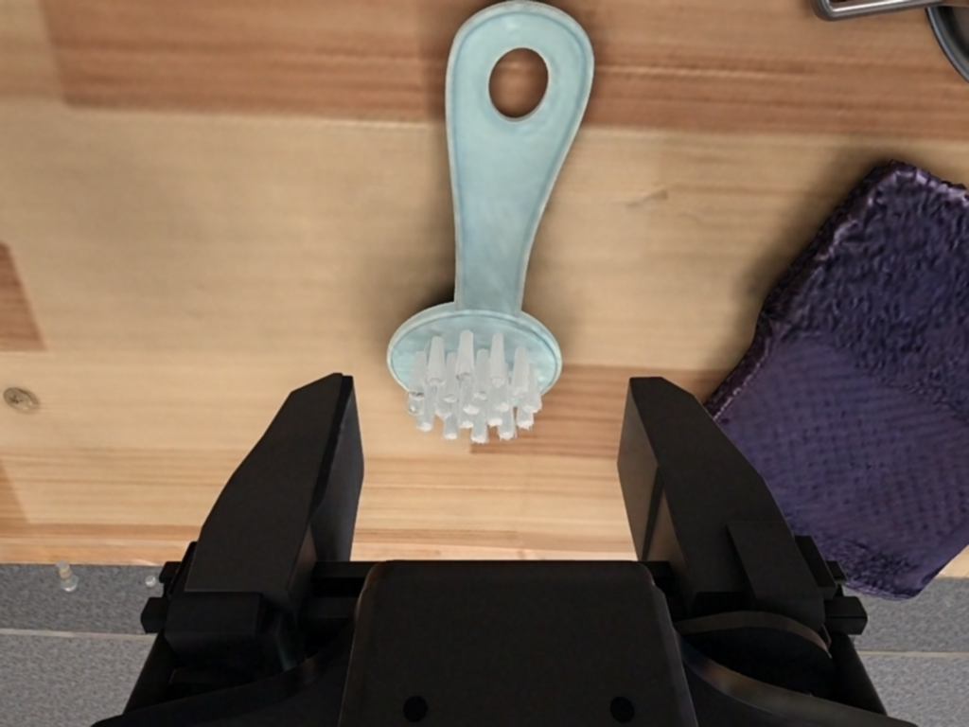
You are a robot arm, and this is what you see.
The distance from the camera to the light blue brush at pixel (486, 372) is 15.1cm.
Laterally, point (913, 367) lies away from the gripper tips by 10.2cm to the right.
Along the gripper's pointing direction, point (913, 367) lies ahead of the fingertips by 3.1cm.
Measured at the fingertips, my distance to point (6, 434) is 14.4cm.
Projected onto the approach axis, the distance from the fingertips to point (524, 517) comes to 3.9cm.
